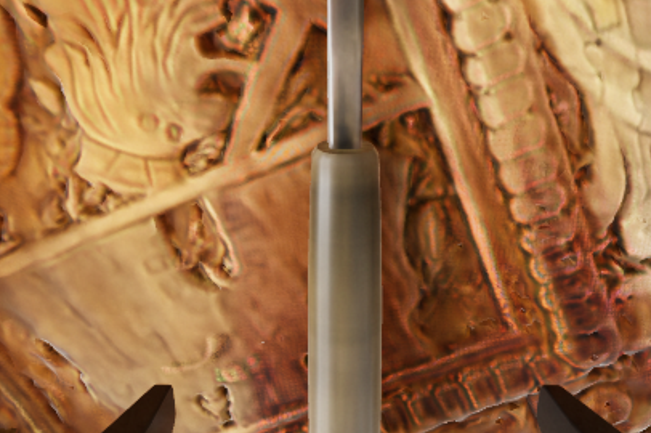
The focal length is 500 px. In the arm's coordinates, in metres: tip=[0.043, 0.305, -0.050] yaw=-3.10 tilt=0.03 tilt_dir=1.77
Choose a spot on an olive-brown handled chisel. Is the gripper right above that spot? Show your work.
Olive-brown handled chisel: pixel (337, 170)
Where the gripper would land: (352, 356)
Gap right in the image ≈ -0.004 m
Gap up in the image ≈ 0.052 m
Image right, in the arm's axes = (cos(yaw), sin(yaw)) = (cos(-3.10), sin(-3.10)) = (-0.999, -0.042)
Image up, in the arm's axes = (-sin(yaw), cos(yaw)) = (0.042, -0.999)
Move = gap right × image right + gap up × image up = -0.004 × (-0.999, -0.042) + 0.052 × (0.042, -0.999) = (0.006, -0.052) m
Target = tip + move = (0.043, 0.305) + (0.006, -0.052) = (0.049, 0.253) m
Distance to move = √(0.006² + (-0.052)²) = 0.052 m
Lined up (within 0.02 m)? 0.052 ≥ 0.02, so no
